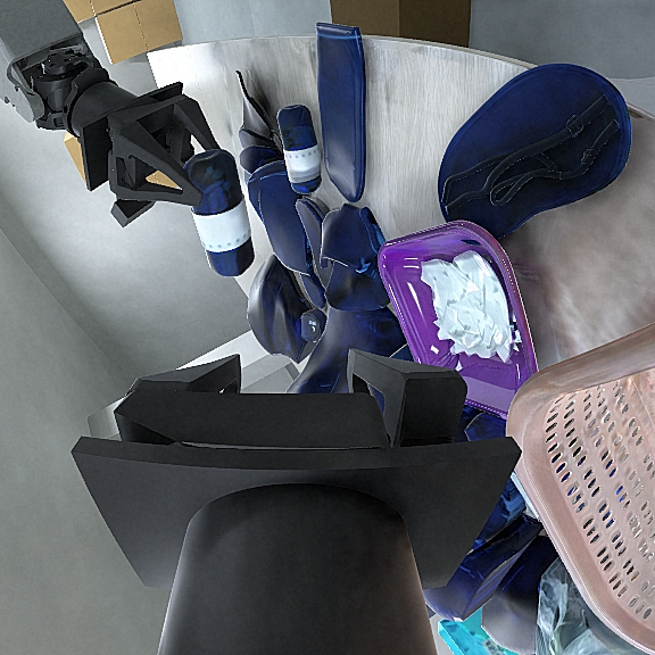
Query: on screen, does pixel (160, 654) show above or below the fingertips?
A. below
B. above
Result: A
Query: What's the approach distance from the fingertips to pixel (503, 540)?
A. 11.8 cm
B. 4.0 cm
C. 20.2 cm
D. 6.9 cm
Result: D
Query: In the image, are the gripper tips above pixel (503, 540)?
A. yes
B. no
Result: A
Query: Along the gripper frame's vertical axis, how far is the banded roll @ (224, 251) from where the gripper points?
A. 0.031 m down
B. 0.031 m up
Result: B
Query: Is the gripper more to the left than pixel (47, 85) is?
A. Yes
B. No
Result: B
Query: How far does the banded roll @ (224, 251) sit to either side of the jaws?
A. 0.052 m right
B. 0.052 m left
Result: B
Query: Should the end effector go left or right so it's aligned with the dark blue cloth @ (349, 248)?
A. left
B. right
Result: B
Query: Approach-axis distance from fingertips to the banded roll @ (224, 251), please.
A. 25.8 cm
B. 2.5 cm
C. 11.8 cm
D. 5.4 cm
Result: C
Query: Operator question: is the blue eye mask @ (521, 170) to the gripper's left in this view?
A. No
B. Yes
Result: A
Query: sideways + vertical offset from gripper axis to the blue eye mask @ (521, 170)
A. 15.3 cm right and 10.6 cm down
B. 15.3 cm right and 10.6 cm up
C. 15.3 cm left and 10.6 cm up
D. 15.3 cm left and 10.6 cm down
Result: B
